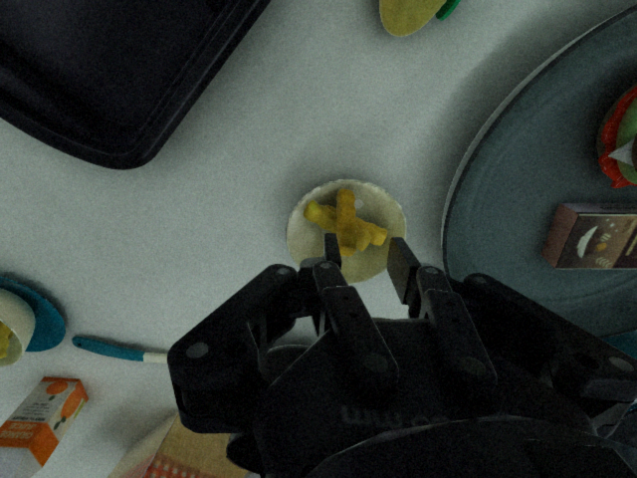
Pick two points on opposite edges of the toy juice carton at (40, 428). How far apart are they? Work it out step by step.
True span ≈ 5.4 cm
Opposite edges: (15, 411), (59, 441)
Span in the image = √((59 - 15)² + (441 - 411)²) = 53 px
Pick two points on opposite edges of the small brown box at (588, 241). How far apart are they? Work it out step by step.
True span ≈ 5.1 cm
Opposite edges: (588, 203), (588, 268)
Span in the image = 268 - 203 = 65 px
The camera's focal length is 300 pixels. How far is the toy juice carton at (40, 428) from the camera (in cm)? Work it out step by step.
Distance = focal length · true span / span in the image = 300 · 5.4 / 53 = 30.6 cm
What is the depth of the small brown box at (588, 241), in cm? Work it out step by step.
Distance = focal length · true span / span in the image = 300 · 5.1 / 65 = 23.5 cm
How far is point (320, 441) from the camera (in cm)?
6.3
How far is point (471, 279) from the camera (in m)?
0.12
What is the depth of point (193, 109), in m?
0.20
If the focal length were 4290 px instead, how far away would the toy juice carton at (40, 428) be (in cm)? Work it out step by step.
Distance = focal length · true span / span in the image = 4290 · 5.4 / 53 = 437.1 cm
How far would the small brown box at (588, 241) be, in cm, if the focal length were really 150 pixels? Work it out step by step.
Distance = focal length · true span / span in the image = 150 · 5.1 / 65 = 11.8 cm
